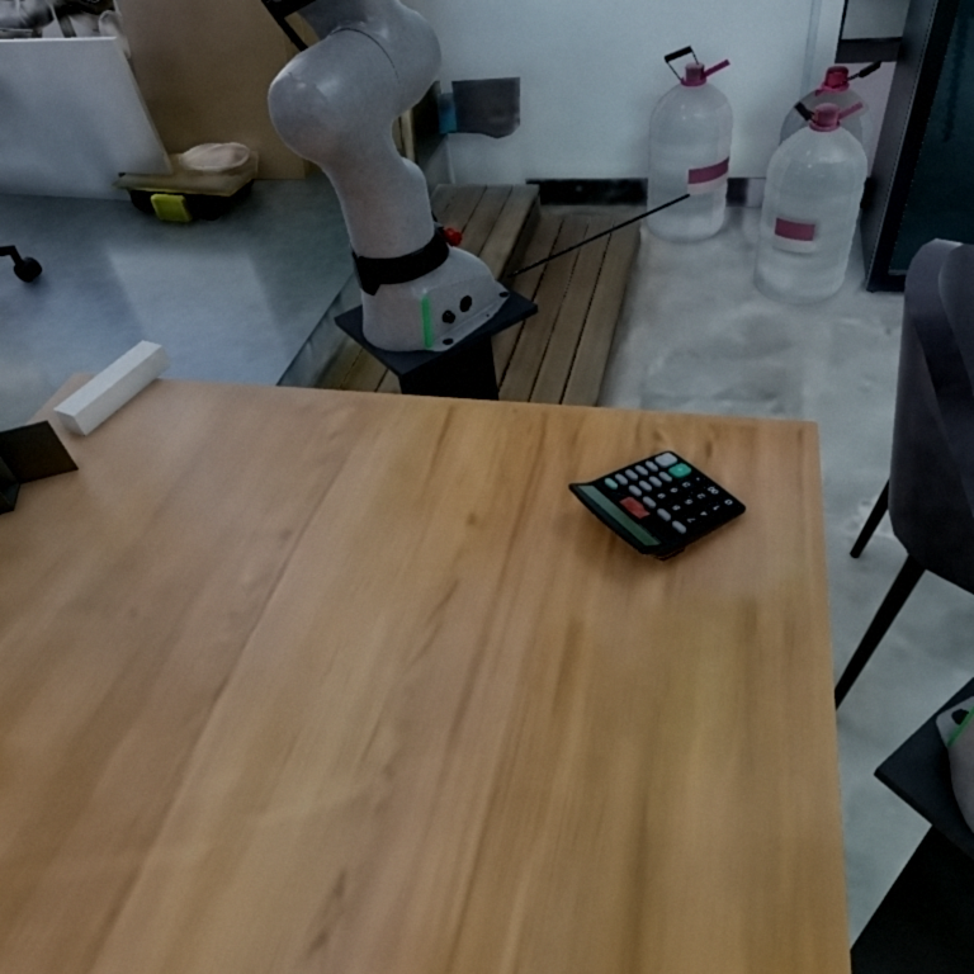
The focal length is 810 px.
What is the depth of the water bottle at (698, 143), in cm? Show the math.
Actual size: about 25.0 cm
Endpoints: (649, 141), (730, 145)
Apparent size = sqrt((730 - 649)^2 + (145 - 141)^2) = 81 px
Depth = focal length * actual size / apparent size = 810 * 25.0 / 81 = 250.0 cm
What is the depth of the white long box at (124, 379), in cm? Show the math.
Actual size: about 17.2 cm
Endpoints: (63, 427), (164, 349)
Apparent size = sqrt((164 - 63)^2 + (427 - 349)^2) = 128 px
Depth = focal length * actual size / apparent size = 810 * 17.2 / 128 = 108.8 cm
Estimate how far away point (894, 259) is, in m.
2.30
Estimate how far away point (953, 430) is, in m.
0.92
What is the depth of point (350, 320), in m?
1.18
